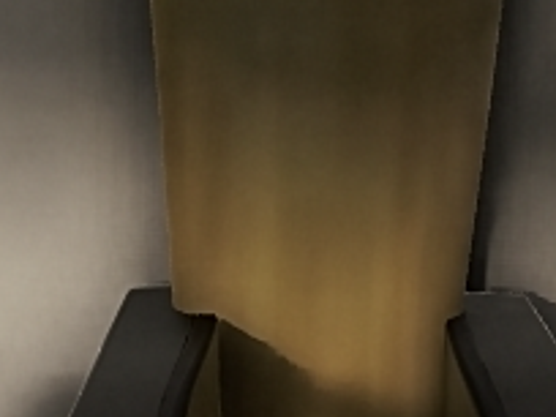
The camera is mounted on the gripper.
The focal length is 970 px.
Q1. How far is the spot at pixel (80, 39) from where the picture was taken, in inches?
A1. 2.7 inches

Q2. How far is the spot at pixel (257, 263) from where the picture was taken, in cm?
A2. 6.4 centimeters

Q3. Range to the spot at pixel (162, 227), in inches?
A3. 2.9 inches

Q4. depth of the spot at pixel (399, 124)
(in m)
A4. 0.061 meters

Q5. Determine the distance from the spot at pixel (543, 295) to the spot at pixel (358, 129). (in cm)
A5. 2.3 centimeters

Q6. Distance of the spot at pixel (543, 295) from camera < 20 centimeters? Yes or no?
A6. yes

